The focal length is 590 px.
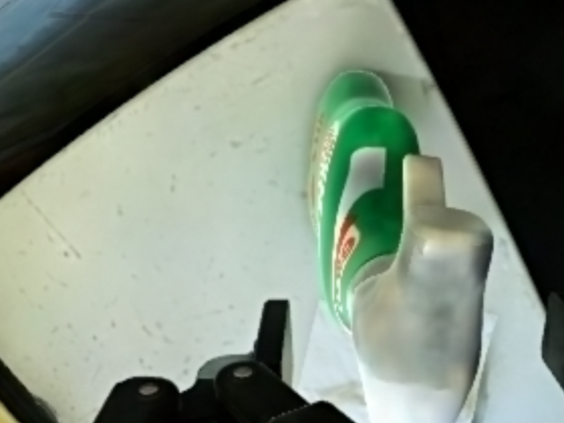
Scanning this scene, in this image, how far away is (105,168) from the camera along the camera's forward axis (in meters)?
0.396

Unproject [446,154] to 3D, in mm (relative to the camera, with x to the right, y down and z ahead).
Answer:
(111, -40, 388)

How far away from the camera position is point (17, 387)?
45.5 cm

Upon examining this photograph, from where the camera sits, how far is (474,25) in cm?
125.1

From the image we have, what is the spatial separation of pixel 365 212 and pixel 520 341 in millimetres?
266

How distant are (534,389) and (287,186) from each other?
0.268m

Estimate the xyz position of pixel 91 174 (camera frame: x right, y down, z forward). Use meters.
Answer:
(-0.133, -0.027, 0.398)

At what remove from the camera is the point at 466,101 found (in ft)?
4.276

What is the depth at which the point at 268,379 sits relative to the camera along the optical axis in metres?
0.109

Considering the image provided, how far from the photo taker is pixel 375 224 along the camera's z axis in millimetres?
227

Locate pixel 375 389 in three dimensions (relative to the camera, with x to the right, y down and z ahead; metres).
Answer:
(0.025, 0.048, 0.151)

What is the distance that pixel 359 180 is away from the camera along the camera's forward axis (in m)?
0.250

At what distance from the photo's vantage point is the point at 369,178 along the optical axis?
0.817 ft

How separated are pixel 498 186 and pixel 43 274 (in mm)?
1179

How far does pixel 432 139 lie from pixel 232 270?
0.167m

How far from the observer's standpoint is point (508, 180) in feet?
4.443

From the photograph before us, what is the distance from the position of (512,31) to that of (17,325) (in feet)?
3.981
